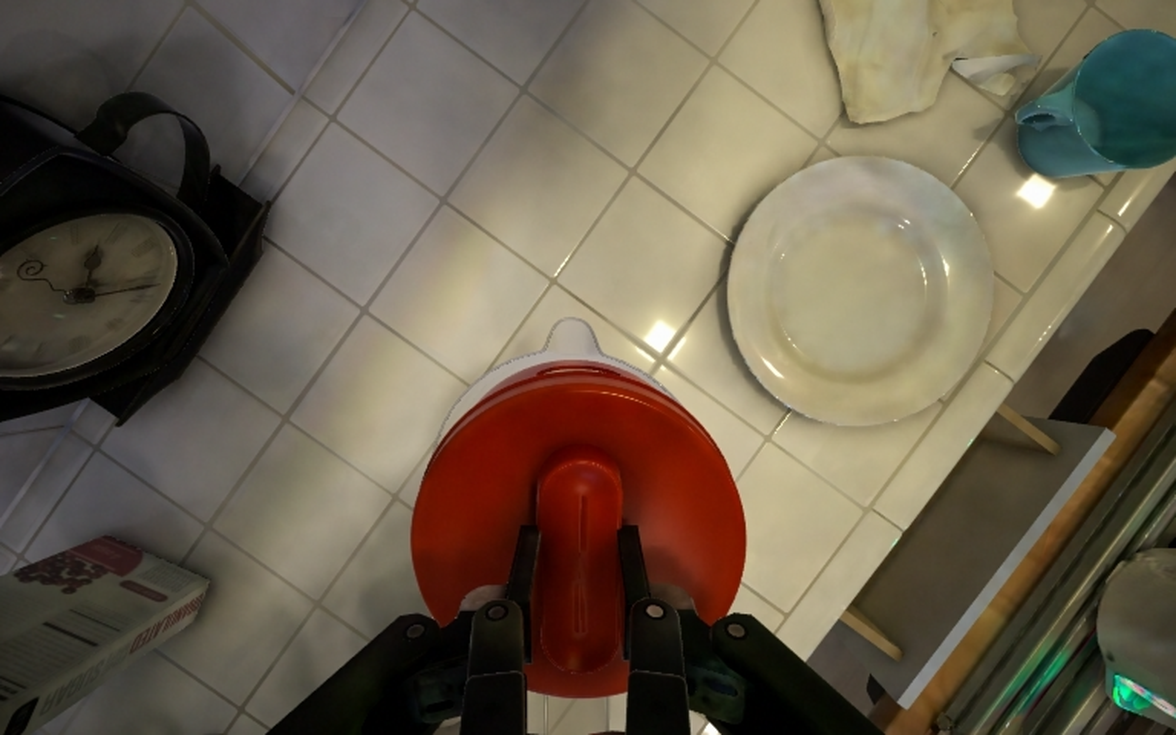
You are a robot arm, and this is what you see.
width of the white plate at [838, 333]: 212 millimetres
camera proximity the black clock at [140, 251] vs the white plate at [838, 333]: the black clock
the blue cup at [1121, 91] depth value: 400 millimetres
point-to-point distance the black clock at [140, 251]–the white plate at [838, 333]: 497 millimetres
